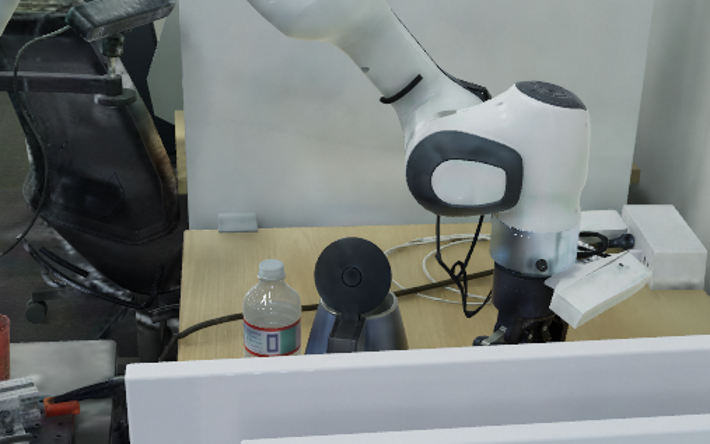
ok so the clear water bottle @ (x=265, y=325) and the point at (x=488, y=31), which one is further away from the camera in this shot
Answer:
the point at (x=488, y=31)
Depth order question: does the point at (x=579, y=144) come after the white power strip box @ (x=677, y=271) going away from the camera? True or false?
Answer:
false
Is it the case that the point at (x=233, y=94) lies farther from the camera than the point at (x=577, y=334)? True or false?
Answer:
true
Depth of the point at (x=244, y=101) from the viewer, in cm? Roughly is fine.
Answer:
175 cm
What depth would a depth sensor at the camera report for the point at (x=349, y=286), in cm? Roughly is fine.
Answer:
113 cm
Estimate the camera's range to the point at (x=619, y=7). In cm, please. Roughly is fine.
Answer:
173 cm
